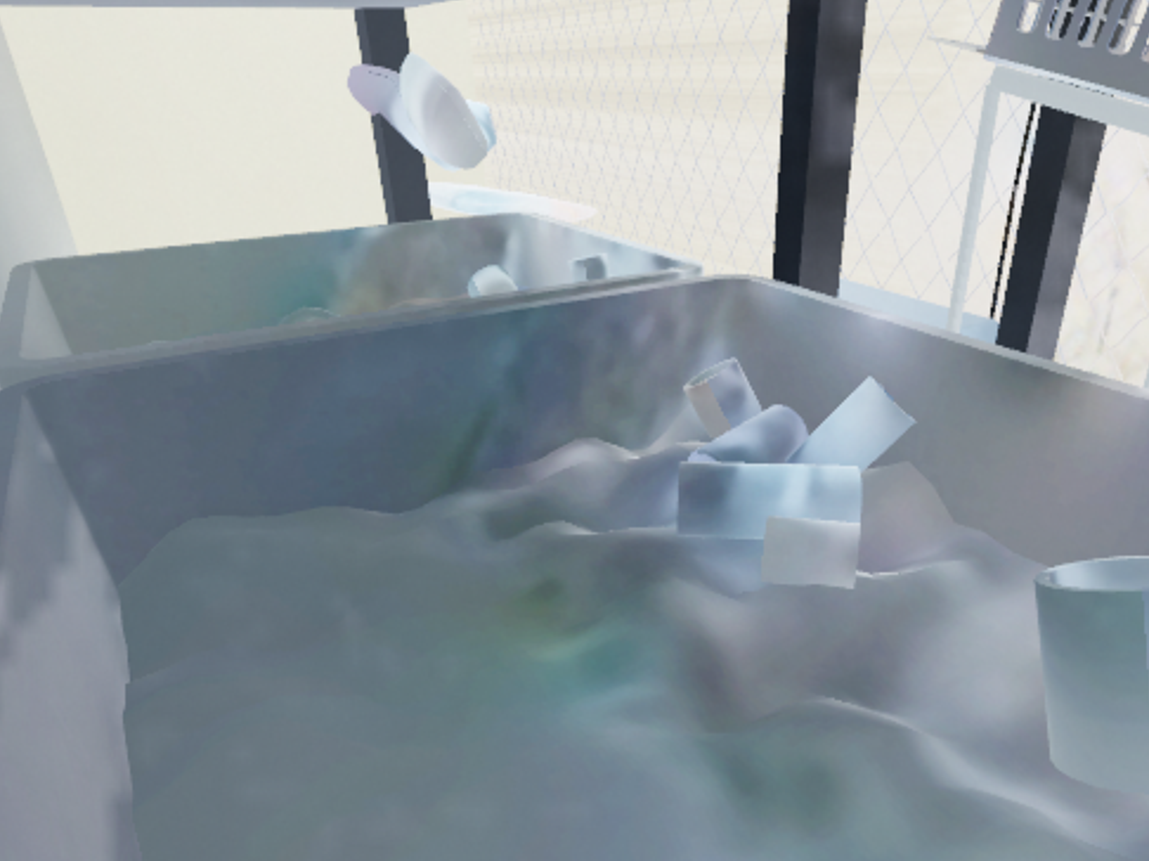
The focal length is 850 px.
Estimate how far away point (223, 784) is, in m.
0.272
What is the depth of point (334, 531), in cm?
44.3
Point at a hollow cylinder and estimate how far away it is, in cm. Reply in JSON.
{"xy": [1114, 722], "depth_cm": 25.5}
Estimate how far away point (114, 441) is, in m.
0.407
